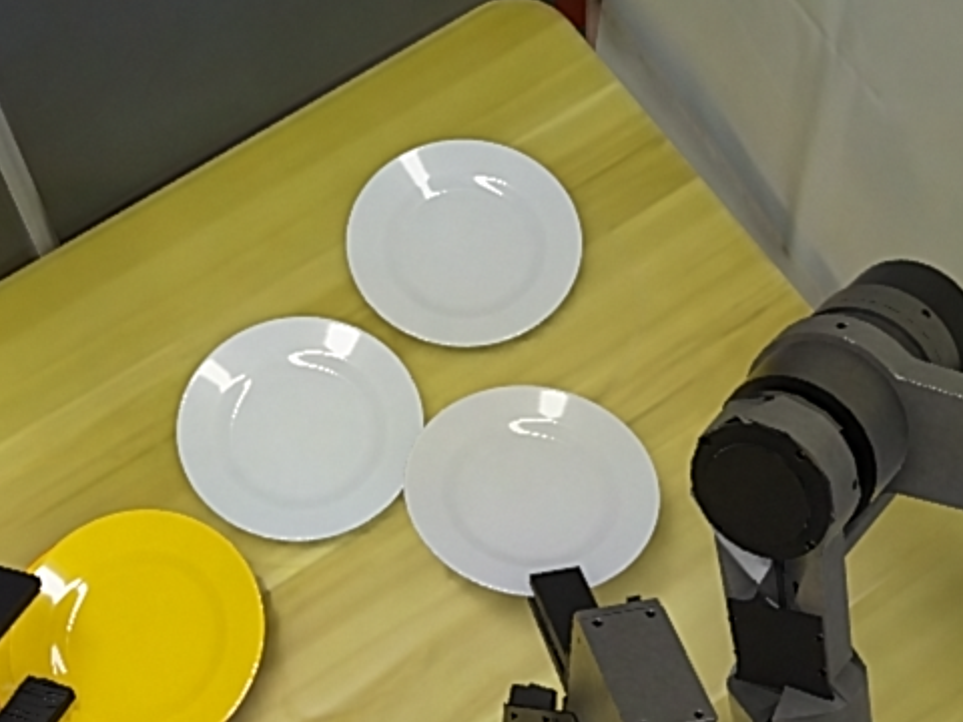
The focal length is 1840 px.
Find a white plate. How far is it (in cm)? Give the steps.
Pixel: (514, 504)
Edge pixels: (407, 505), (655, 472)
Size in the image = sqrt((655 - 407)^2 + (505 - 472)^2) = 250 px
Actual size: about 14.3 cm
Depth = focal length * actual size / size in the image = 1840 * 14.3 / 250 = 105.2 cm
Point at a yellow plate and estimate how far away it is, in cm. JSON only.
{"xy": [113, 614], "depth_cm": 103.2}
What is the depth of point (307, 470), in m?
1.084
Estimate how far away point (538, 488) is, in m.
1.045
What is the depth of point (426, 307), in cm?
112.0
